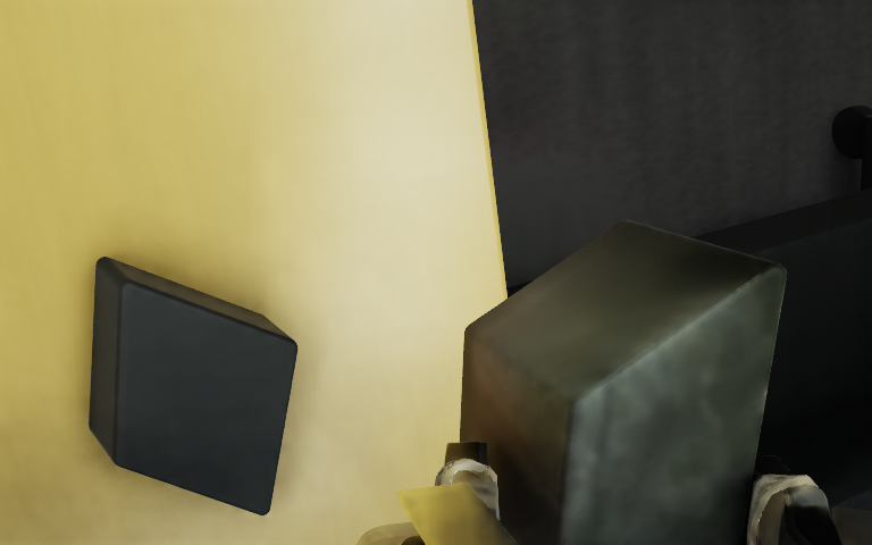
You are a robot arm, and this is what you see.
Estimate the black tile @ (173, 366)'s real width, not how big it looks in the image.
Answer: approximately 0.049 metres
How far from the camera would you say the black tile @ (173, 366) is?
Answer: approximately 0.226 metres
